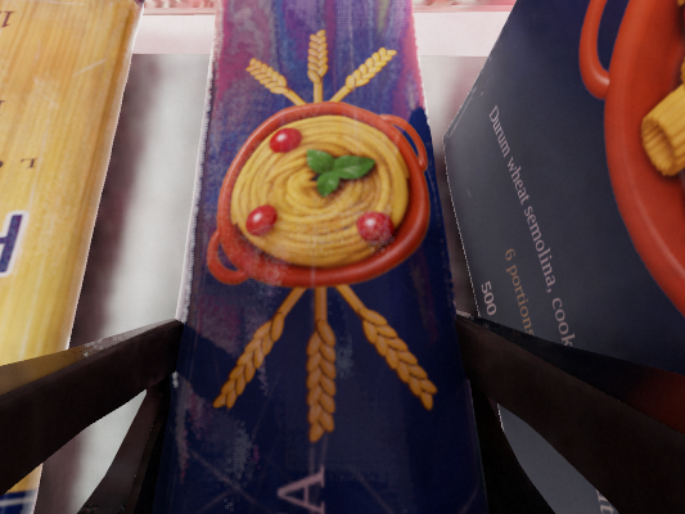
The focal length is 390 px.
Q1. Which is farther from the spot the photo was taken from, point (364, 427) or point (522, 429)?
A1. Point (522, 429)

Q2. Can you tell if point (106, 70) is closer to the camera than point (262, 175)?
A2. No

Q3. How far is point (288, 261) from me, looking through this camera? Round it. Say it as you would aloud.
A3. Eight centimetres

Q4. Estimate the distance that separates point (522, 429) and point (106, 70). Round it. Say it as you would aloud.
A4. Sixteen centimetres

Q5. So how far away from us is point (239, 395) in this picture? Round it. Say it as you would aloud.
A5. Seven centimetres

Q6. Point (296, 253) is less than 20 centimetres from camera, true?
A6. Yes

